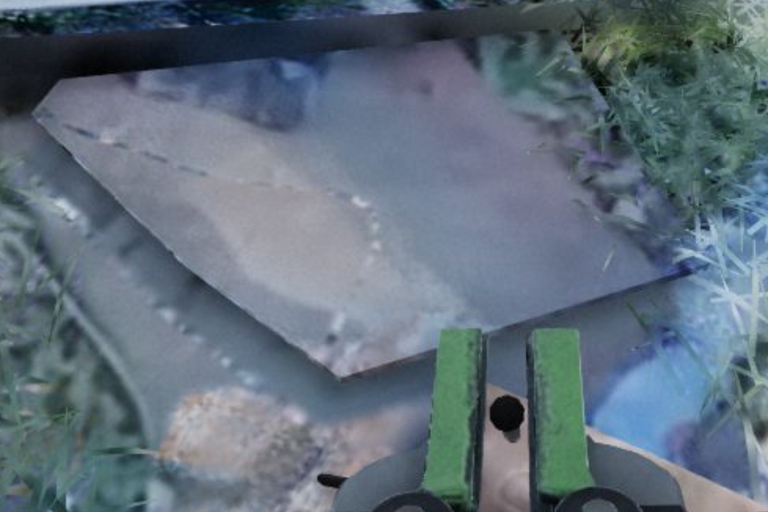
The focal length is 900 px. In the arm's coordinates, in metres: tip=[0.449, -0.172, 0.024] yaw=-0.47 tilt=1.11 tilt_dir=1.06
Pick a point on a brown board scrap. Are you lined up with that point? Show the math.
Brown board scrap: at (303, 159)
Going straight down, the gripper lands at: (494, 482)
Gap right in the picture ≈ -0.062 m
Gap up in the picture ≈ 0.121 m
Picture right, in the arm's axes = (cos(yaw), sin(yaw)) = (cos(-0.47), sin(-0.47)) = (0.892, -0.453)
Picture up, in the arm's axes = (-sin(yaw), cos(yaw)) = (0.453, 0.892)
Move = gap right × picture right + gap up × picture up = -0.062 × (0.892, -0.453) + 0.121 × (0.453, 0.892) = (0.000, 0.136) m
Target = tip + move = (0.449, -0.172) + (0.000, 0.136) = (0.449, -0.036) m
Length of the move = √(0.000² + 0.136²) = 0.136 m
Lined up (within 0.02 m)? 0.136 ≥ 0.02, so no
